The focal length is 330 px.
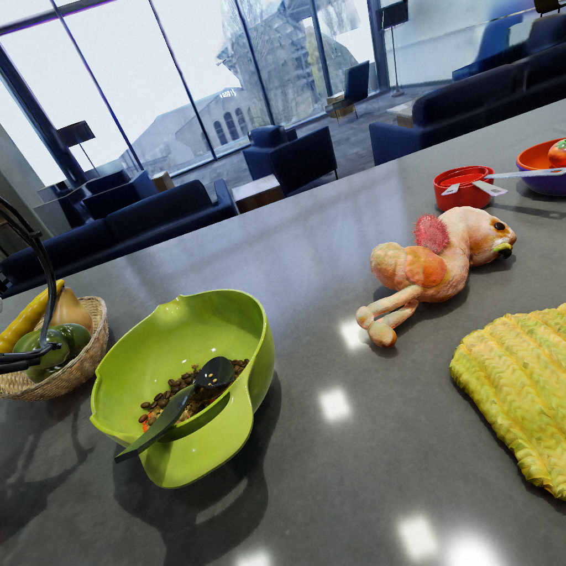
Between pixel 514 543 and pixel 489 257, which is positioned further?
pixel 489 257

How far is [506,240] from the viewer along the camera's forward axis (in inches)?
15.23

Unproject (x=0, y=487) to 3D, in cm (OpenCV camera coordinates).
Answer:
(-32.0, 23.1, 37.0)

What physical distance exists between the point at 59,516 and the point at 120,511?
70 millimetres

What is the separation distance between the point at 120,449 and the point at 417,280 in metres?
0.38

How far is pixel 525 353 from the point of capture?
0.27 metres

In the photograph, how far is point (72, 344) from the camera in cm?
45.3

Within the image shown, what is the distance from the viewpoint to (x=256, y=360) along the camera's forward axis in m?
0.28

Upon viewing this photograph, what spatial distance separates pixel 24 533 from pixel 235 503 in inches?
8.61

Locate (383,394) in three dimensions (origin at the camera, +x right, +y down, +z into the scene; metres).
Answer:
(0.097, 0.108, 0.315)

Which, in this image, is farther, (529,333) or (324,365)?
(324,365)

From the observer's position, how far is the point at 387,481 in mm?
254

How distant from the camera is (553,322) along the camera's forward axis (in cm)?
27.7

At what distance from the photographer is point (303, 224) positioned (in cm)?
70.1

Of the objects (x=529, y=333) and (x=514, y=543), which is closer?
(x=514, y=543)

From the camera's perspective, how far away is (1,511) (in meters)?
0.34

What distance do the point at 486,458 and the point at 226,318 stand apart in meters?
0.29
